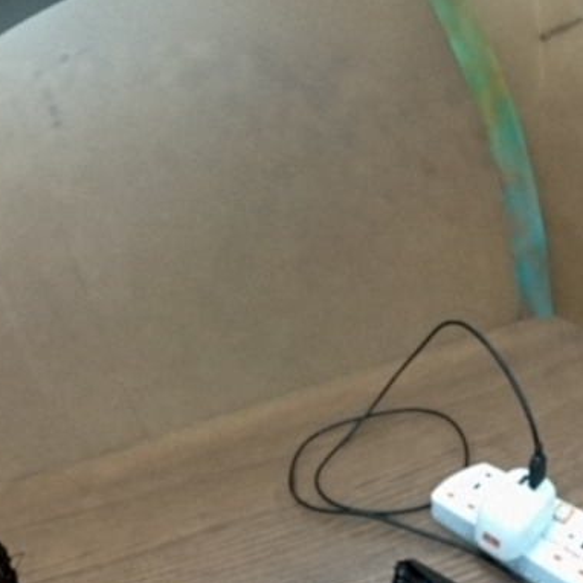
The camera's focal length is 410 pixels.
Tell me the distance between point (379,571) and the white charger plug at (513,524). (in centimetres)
Straight line: 11.6 cm.
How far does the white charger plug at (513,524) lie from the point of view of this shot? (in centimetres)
The white charger plug at (513,524) sits about 20.4 cm away.
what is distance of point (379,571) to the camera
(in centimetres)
Its depth is about 25.6 cm.
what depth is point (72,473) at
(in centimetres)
It's 53.1 cm away.
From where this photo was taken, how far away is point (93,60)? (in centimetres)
Roughly 50.5 cm from the viewpoint.
